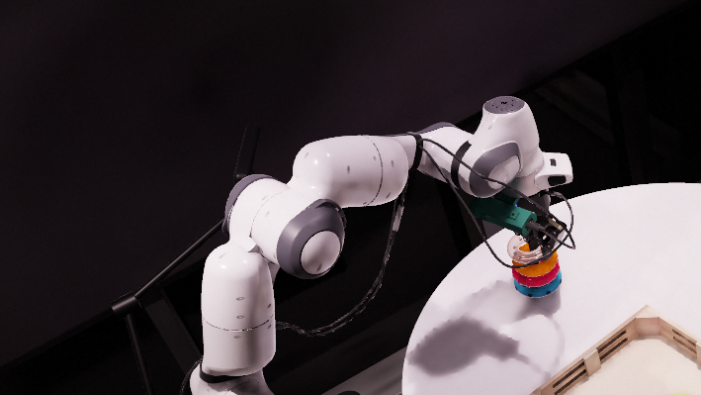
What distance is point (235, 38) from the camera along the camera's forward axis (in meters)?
2.40

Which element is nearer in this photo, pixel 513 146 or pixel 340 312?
pixel 513 146

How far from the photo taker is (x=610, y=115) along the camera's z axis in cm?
329.8

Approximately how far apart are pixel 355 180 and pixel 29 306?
141.5 centimetres

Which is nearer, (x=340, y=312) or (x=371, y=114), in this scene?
(x=371, y=114)

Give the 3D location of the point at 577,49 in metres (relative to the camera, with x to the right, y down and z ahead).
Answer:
(0.668, -0.435, 2.849)

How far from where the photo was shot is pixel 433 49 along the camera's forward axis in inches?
104.36

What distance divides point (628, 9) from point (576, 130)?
53.0 centimetres

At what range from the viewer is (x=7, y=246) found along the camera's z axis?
2421 millimetres

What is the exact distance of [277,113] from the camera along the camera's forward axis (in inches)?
100.36

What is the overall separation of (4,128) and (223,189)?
0.59 meters

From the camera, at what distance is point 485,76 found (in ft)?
9.07

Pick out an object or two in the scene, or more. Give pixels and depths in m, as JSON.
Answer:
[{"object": "blue ring", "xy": [556, 281], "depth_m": 1.891}]

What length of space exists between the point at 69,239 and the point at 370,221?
100.1 cm

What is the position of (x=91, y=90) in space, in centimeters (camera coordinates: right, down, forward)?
(-62.2, -25.6, 231.7)

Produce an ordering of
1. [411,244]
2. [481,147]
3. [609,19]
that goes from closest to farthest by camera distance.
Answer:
1. [481,147]
2. [609,19]
3. [411,244]

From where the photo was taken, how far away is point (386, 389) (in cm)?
330.1

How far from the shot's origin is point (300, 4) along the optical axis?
2429mm
